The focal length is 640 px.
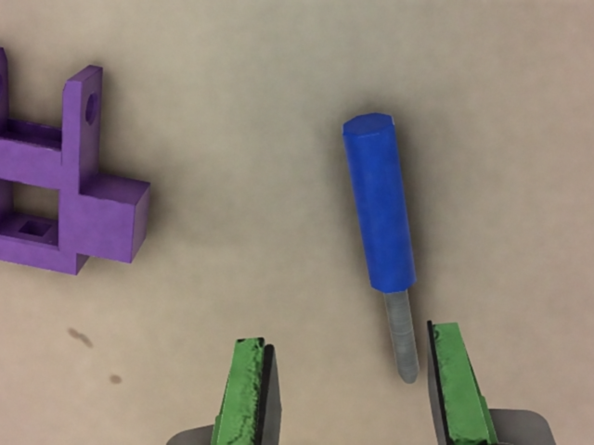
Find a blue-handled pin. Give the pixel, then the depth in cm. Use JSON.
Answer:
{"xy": [380, 138], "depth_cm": 18.0}

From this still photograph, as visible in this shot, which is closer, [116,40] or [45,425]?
[116,40]

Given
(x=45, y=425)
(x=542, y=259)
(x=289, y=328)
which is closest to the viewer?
(x=542, y=259)

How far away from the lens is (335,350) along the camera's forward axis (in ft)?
0.790

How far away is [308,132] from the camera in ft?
0.661

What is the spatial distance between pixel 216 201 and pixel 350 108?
55 millimetres

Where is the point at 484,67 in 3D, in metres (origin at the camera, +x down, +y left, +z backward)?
(-0.046, -0.055, -0.189)

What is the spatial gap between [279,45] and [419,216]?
0.072 metres

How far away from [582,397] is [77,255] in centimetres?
19.1

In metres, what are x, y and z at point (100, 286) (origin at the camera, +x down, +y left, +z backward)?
(0.024, 0.073, -0.235)

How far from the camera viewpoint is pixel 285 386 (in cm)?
25.1

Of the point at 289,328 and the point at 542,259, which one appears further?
the point at 289,328

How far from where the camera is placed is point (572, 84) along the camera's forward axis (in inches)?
7.45

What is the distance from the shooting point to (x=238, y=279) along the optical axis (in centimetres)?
22.9

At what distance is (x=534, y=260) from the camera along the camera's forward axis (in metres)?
0.217

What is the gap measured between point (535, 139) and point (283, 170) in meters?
0.078

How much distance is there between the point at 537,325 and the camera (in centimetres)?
22.9

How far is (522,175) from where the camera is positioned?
8.01 inches
